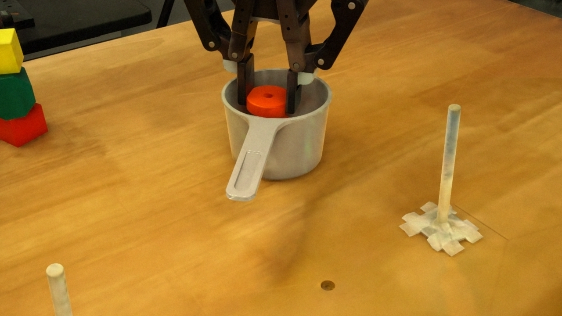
### Work out how far the white post at [54, 269] is from the camera's viewpoint.
1: 51 centimetres 2: 13 centimetres 3: 6 centimetres 4: 25 centimetres
4: 25 centimetres

### Depth difference? the surface at [500, 120] vs. the surface at [106, 311].
1: 18 centimetres 2: 39 centimetres 3: 9 centimetres
1: 18 centimetres

### Given the surface at [531, 158] and the surface at [401, 63], return the one closer to the camera.
1: the surface at [531, 158] 2: the surface at [401, 63]
1: the surface at [531, 158]

### Is distance camera to the surface at [391, 58] smaller than 100 centimetres?
1: No 2: Yes
2: Yes

